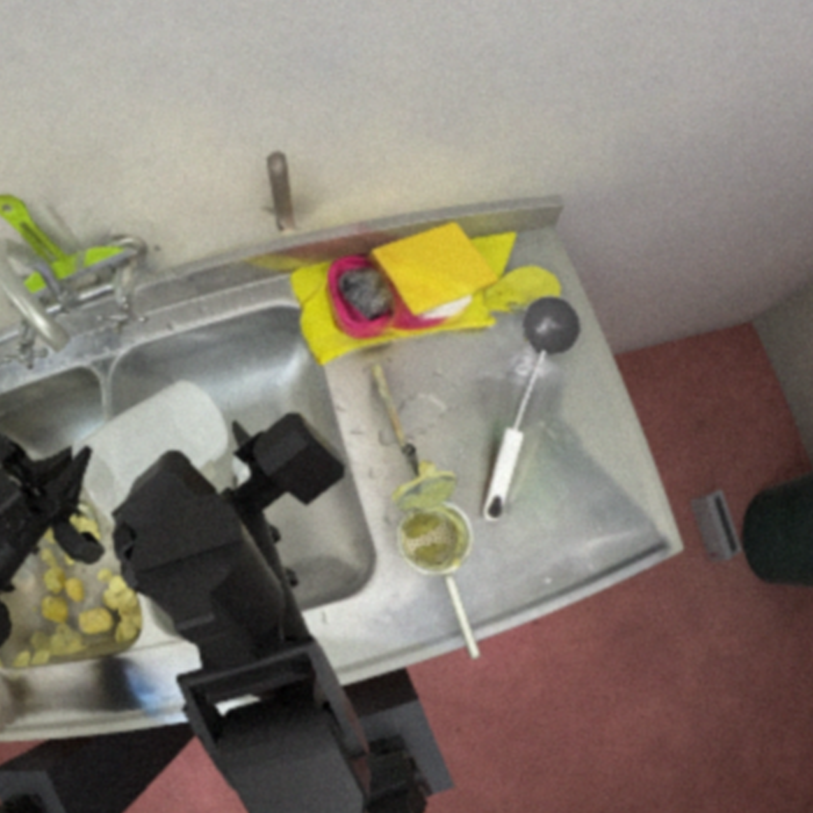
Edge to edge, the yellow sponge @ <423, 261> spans 12.5 centimeters.
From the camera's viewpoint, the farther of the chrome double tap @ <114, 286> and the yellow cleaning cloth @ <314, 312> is the yellow cleaning cloth.
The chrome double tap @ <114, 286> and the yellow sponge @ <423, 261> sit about 40.8 centimeters from each other.
